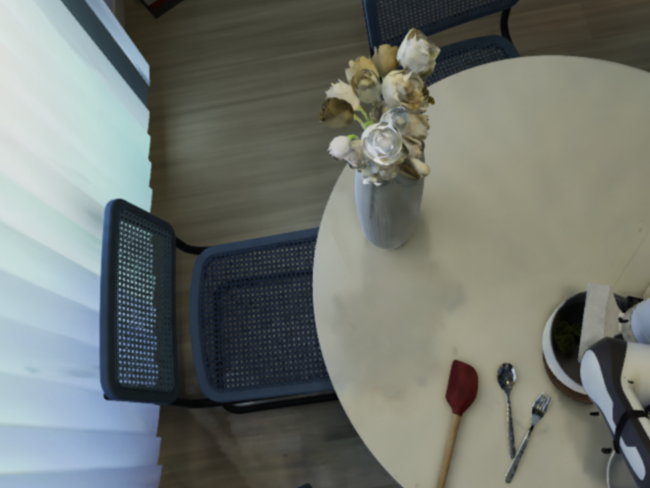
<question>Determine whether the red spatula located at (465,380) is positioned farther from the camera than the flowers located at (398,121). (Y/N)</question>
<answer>Y</answer>
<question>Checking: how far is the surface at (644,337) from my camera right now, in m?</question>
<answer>0.97 metres</answer>
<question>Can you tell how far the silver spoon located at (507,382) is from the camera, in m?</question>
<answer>1.37 metres</answer>
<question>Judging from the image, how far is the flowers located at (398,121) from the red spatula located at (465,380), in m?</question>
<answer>0.68 metres</answer>
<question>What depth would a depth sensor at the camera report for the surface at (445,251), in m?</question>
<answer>1.46 metres</answer>
